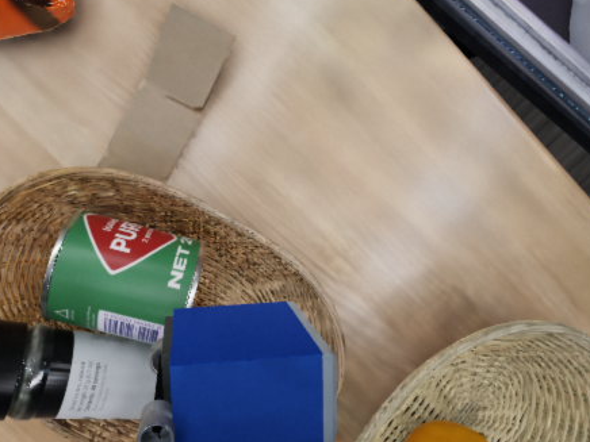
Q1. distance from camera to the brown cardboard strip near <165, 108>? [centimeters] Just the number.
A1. 24.9

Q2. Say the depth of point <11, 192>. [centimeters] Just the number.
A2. 19.1

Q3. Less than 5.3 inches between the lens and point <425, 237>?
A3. nope

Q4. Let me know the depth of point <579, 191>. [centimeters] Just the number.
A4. 31.4

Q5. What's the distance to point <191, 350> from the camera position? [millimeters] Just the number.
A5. 132

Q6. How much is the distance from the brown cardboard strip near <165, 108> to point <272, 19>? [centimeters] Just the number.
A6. 8.8

